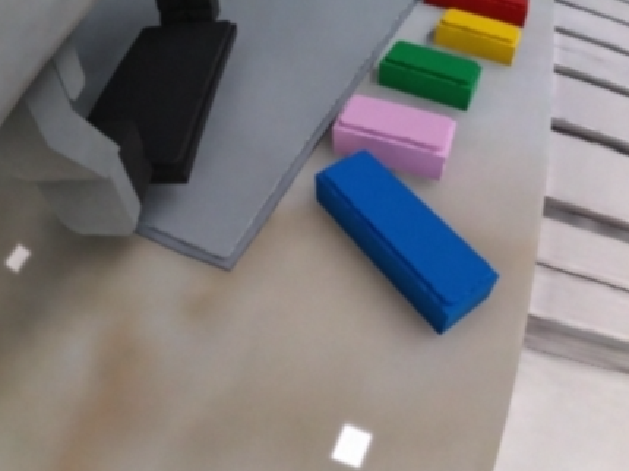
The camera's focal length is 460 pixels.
width of the blue toy block @ column 436, row 261?
=> 18 millimetres
Tell me the distance between the light pink building block @ column 410, row 139 and the yellow toy brick @ column 467, row 28.
[A] 72 millimetres
[B] 44 millimetres
[C] 16 millimetres
[D] 26 millimetres
=> A
How long is the blue toy block @ column 436, row 261 at its longest point?
[A] 48 millimetres
[B] 5 millimetres
[C] 10 millimetres
[D] 22 millimetres
=> A
Calculate the distance from the blue toy block @ column 436, row 261 to the green toy block @ column 442, row 79.
[A] 39 millimetres
[B] 71 millimetres
[C] 228 millimetres
[D] 127 millimetres
=> B
So how long's the green toy block @ column 442, row 79?
[A] 22 millimetres
[B] 72 millimetres
[C] 33 millimetres
[D] 49 millimetres
=> C
